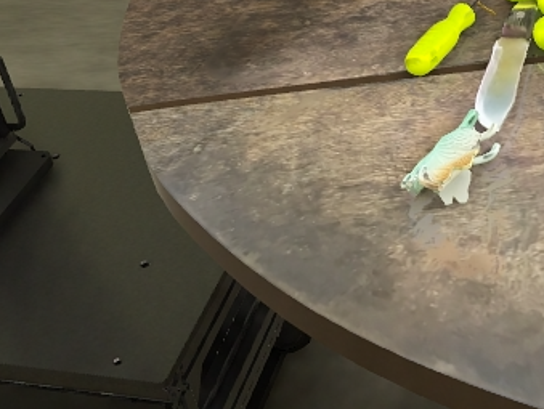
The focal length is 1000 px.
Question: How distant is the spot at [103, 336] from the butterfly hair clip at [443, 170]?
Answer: My estimate is 0.582 m.

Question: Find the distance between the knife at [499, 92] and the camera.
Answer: Roughly 0.668 m.

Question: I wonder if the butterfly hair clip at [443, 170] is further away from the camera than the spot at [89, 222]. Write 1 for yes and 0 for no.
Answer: 0

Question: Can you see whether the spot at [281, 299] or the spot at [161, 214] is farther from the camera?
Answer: That's the spot at [161, 214].

